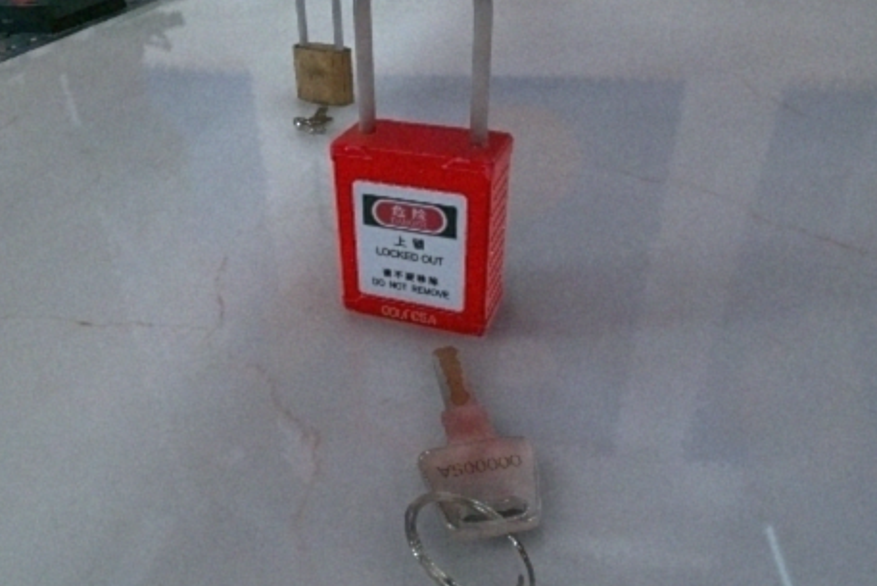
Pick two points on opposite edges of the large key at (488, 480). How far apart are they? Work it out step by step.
Real size ≈ 2.2 cm
Endpoints: (418, 475), (538, 484)
Size in the image = √((538 - 418)² + (484 - 475)²) = 120 px
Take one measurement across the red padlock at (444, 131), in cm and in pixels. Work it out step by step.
Real size ≈ 3.9 cm
Endpoints: (351, 125), (512, 137)
Size in the image = √((512 - 351)² + (137 - 125)²) = 161 px
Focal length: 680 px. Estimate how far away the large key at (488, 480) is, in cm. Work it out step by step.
Depth = focal length × real size / size in the image = 680 × 2.2 / 120 = 12.5 cm
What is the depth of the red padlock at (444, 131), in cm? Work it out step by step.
Depth = focal length × real size / size in the image = 680 × 3.9 / 161 = 16.5 cm
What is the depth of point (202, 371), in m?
0.161
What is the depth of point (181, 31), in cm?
48.7
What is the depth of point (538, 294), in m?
0.184
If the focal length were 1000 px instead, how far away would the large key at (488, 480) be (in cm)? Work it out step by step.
Depth = focal length × real size / size in the image = 1000 × 2.2 / 120 = 18.3 cm
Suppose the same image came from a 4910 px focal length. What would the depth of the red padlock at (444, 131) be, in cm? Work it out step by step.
Depth = focal length × real size / size in the image = 4910 × 3.9 / 161 = 118.9 cm
